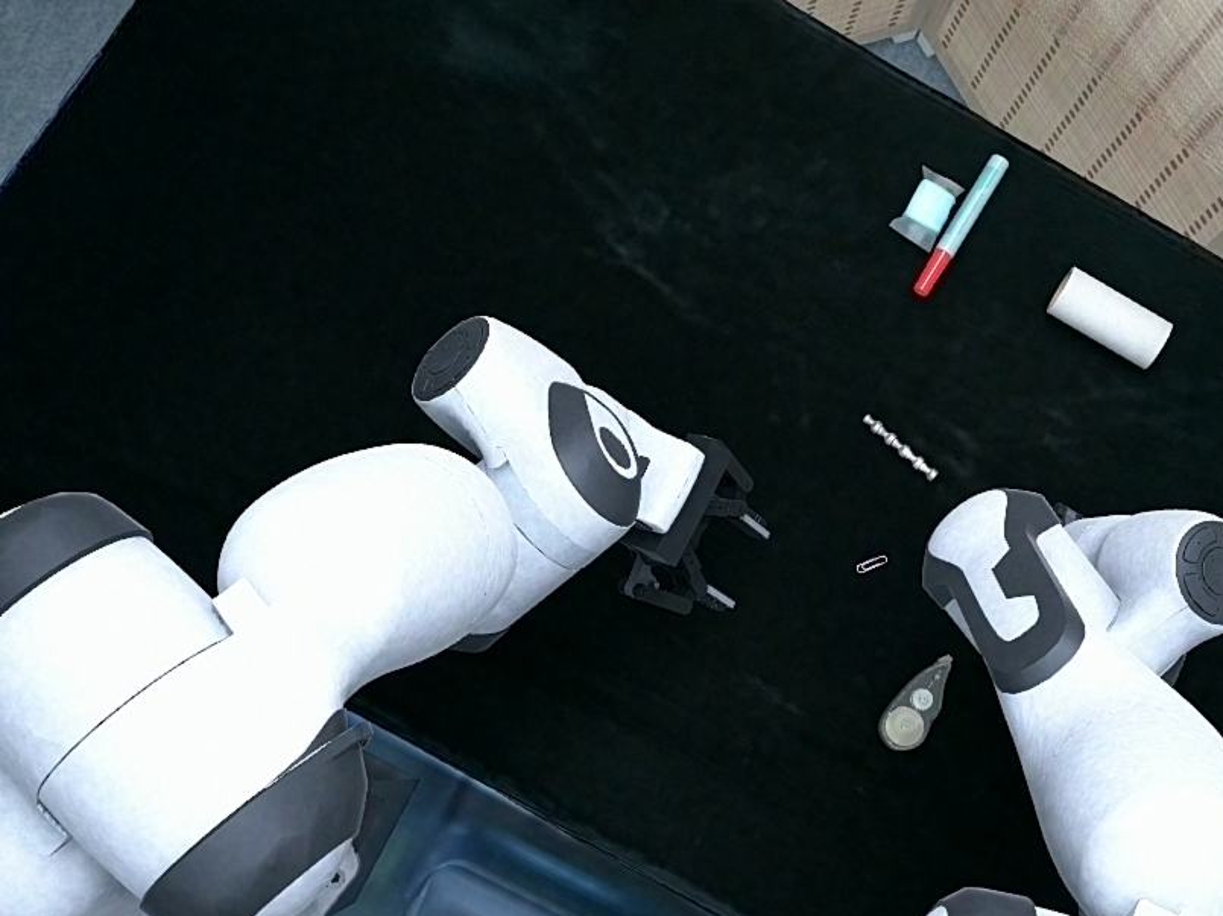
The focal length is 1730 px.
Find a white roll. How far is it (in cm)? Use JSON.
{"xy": [1132, 321], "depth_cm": 149.5}
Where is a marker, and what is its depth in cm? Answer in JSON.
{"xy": [985, 187], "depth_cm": 153.0}
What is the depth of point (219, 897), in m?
0.720
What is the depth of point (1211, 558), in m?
1.121
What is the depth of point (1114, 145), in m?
2.017
